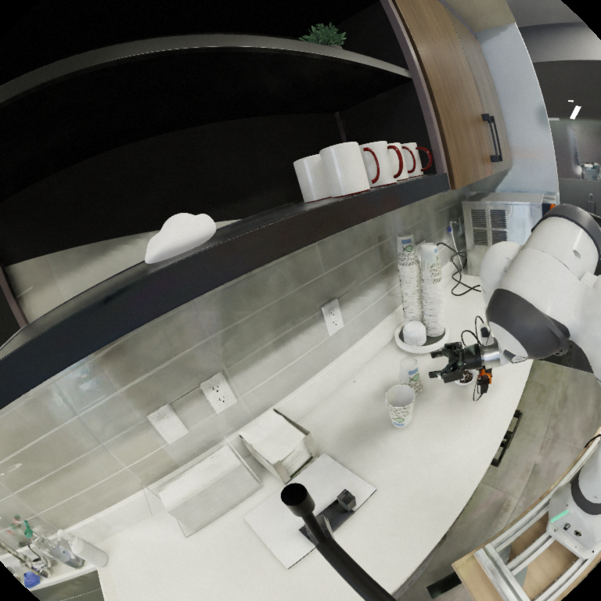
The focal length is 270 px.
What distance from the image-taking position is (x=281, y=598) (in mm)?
339

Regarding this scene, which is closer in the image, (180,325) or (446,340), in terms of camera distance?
(180,325)

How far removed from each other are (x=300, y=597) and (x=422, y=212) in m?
1.462

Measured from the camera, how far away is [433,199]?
122.4 centimetres

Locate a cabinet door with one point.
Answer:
(445, 72)

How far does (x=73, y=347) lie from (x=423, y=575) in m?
1.543

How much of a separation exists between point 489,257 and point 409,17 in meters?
0.748

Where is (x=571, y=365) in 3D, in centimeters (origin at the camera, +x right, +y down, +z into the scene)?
(214.5, 51.1, 136.4)

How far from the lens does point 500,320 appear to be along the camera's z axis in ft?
0.818

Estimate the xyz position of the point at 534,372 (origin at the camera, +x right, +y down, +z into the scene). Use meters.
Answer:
(1.789, 0.546, 1.502)

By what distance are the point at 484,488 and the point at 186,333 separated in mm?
1616

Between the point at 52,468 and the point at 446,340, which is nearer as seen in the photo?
the point at 52,468

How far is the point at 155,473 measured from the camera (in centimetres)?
59.9

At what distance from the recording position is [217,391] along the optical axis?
0.685 m

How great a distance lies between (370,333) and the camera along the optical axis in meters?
1.030

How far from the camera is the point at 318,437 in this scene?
77.5 cm

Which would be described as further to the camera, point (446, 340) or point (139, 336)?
point (446, 340)

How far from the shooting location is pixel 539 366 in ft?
4.985

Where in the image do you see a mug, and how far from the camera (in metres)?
[342, 183], 0.452 metres
